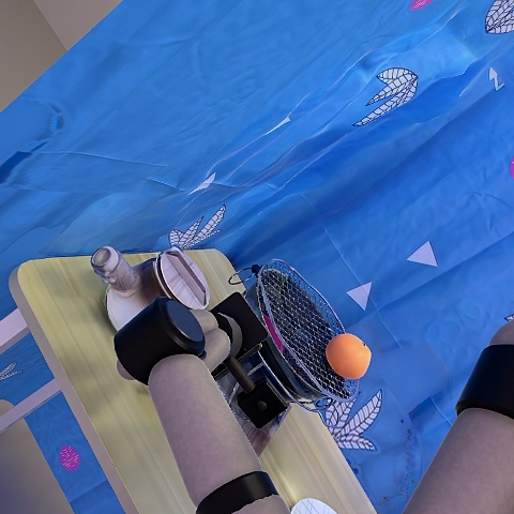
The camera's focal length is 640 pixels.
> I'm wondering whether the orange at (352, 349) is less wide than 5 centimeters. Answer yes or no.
no
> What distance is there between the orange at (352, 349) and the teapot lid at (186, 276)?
28.3 centimeters
